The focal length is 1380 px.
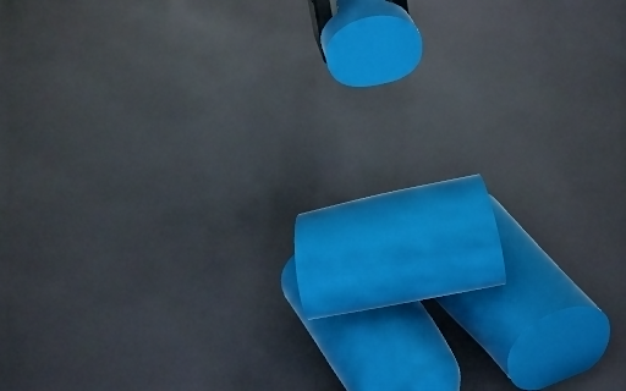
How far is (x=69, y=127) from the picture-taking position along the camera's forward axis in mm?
483

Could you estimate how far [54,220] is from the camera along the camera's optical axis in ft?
1.434

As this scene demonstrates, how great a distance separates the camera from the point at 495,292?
34.1 cm

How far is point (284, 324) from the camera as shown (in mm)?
377

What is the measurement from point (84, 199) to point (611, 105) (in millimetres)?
171

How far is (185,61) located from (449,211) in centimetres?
20.1

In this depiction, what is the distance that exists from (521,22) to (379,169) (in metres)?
0.096

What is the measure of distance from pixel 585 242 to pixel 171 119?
0.160 m

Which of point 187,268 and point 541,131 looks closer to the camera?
point 187,268

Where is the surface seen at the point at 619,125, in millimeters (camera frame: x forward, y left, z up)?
(428, -95, 22)

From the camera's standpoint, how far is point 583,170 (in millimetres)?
412

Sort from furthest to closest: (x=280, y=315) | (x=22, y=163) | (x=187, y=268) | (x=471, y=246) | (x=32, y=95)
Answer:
(x=32, y=95), (x=22, y=163), (x=187, y=268), (x=280, y=315), (x=471, y=246)

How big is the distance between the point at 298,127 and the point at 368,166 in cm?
3.6

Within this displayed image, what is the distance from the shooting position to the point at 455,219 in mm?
330

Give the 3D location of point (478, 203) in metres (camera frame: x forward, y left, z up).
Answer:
(0.331, -0.040, -0.002)

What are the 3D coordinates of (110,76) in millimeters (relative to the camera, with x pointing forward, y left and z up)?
(508, 75, 44)

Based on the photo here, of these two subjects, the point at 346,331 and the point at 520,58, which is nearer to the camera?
the point at 346,331

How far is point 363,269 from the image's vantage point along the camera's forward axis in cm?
32.9

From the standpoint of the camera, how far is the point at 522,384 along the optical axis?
13.28 inches

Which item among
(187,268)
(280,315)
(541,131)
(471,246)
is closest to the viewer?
(471,246)

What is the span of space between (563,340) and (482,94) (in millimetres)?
139

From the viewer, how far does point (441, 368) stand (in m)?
0.329
